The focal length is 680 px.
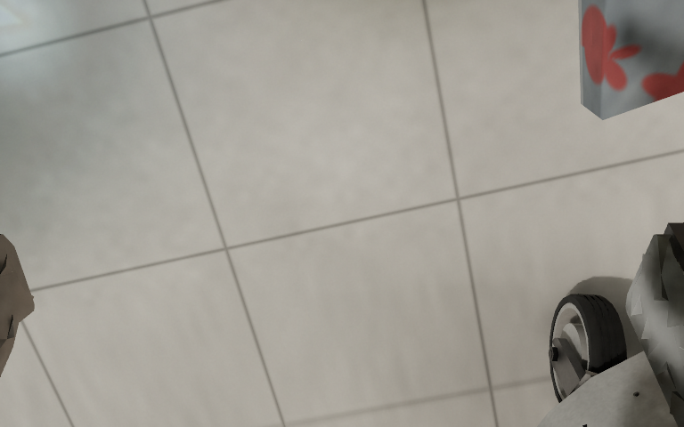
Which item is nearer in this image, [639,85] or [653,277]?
[653,277]

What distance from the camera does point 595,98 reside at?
16.26 inches

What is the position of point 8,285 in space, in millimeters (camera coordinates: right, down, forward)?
(-44, 10, 91)

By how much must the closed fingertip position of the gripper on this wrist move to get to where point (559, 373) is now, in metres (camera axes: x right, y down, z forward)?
(0.291, 0.205, 0.811)

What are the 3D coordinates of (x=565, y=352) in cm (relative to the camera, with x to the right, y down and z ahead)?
(29.1, 18.2, 89.0)

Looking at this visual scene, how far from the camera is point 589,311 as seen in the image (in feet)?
2.872

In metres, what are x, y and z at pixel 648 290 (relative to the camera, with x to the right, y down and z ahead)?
(0.041, 0.010, 0.091)

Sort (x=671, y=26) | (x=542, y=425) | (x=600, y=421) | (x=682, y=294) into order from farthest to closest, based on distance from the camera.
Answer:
(x=542, y=425)
(x=600, y=421)
(x=671, y=26)
(x=682, y=294)

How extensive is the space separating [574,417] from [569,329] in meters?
0.164

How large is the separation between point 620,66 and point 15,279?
1.211 feet

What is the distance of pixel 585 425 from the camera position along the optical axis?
77.0 centimetres

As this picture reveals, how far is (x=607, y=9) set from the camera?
37.1 cm

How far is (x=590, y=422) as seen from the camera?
76.8 centimetres

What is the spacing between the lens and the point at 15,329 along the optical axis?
9.1cm

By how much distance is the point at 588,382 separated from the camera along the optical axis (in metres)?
0.809

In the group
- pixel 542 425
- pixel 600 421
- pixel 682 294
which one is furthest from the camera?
pixel 542 425

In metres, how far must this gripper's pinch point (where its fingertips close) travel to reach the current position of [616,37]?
0.340

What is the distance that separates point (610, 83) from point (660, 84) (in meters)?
0.028

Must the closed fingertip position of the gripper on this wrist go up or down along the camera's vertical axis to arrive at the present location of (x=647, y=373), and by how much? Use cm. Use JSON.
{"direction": "down", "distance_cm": 17.2}

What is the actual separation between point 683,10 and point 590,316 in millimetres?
575

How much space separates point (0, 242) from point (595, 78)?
0.384 m

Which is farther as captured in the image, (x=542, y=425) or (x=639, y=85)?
(x=542, y=425)

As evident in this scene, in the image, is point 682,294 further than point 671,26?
No

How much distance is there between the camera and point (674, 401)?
0.271ft

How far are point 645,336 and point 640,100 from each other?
0.345m

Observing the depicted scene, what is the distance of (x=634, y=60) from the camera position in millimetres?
384

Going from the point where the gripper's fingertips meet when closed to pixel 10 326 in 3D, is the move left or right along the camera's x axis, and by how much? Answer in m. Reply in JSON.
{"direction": "left", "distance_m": 0.042}
